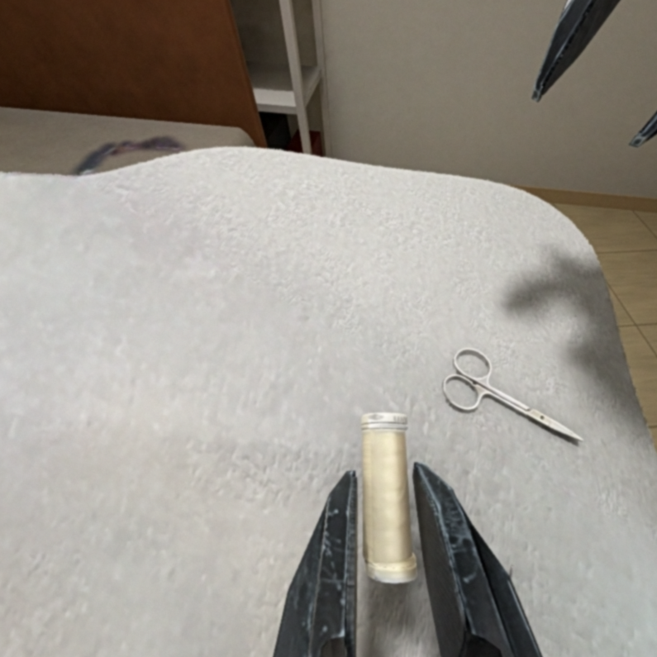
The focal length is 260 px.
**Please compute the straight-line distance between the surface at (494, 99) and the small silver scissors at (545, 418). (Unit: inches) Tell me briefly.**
About 66.8 inches apart.

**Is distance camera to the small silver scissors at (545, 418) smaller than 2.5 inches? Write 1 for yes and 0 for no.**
0

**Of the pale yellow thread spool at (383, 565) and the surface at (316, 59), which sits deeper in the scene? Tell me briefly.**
It would be the surface at (316, 59).

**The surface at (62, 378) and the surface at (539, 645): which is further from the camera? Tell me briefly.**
The surface at (62, 378) is the more distant one.

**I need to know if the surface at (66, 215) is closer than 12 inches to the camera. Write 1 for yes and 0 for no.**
1

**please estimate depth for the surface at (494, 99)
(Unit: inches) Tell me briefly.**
Depth: 48.8 inches.

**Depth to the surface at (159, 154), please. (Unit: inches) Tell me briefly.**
It's 35.7 inches away.

